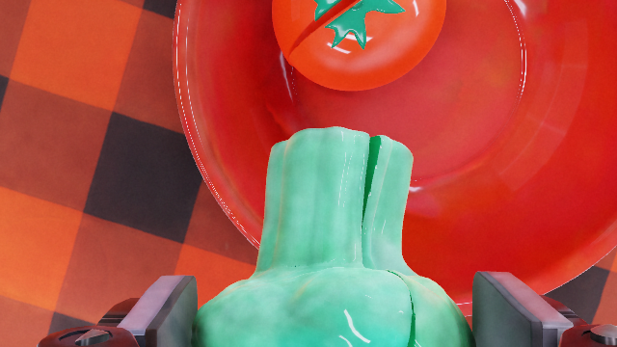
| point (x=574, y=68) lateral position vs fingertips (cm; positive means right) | 9.1 |
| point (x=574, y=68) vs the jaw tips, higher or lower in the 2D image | higher |
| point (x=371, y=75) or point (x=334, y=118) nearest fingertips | point (x=371, y=75) |
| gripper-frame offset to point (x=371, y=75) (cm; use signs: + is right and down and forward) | [1.5, -5.1, 9.4] |
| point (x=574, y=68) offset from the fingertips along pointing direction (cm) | 12.4 |
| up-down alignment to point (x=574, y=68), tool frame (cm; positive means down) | -5.5 |
